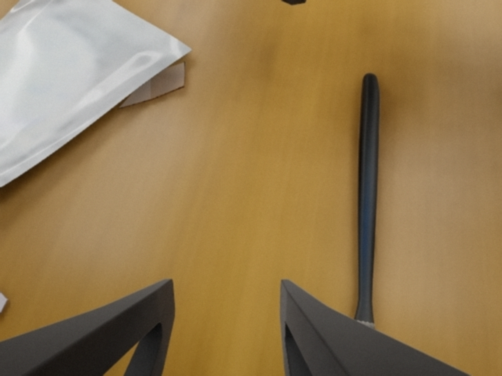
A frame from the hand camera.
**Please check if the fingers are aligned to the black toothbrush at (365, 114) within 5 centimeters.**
No

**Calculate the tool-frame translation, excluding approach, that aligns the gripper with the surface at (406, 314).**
To line the gripper up with the surface at (406, 314) in its own frame, it should move 8.7 centimeters to the right and 4.0 centimeters down.

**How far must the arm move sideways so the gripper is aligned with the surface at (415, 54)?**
12.8 centimeters to the right, roughly.

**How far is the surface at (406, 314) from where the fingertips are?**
The gap is 10.4 centimeters.

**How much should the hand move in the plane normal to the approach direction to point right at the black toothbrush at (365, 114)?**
It's 8.0 centimeters to the right and 5.7 centimeters up.

